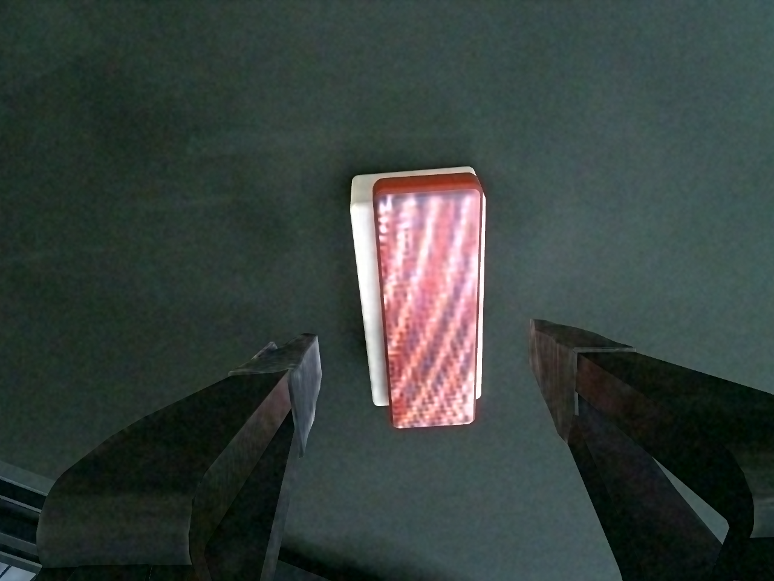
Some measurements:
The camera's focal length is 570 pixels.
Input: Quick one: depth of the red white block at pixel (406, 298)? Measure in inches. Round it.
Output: Around 6 inches
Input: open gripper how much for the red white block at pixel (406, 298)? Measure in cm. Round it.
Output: Around 3 centimeters
